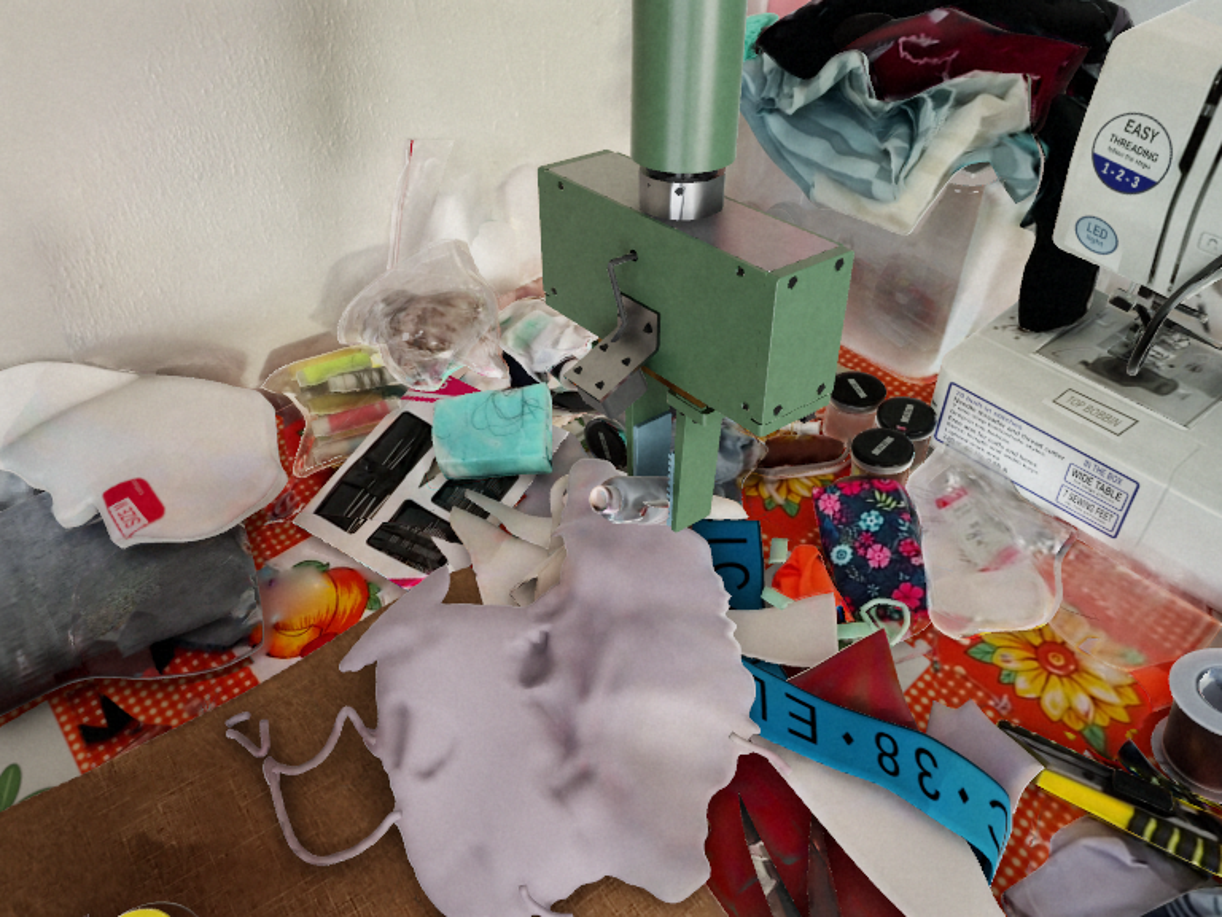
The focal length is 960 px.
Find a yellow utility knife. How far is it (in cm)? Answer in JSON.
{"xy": [1062, 772], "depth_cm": 50.6}
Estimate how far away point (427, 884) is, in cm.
46.0
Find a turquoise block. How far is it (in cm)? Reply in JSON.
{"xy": [521, 438], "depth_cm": 65.5}
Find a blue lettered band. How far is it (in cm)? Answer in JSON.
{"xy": [772, 709], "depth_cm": 50.3}
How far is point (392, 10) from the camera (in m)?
0.660
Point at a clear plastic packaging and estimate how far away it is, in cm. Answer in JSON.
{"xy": [1011, 556], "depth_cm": 61.1}
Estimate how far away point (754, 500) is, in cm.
67.9
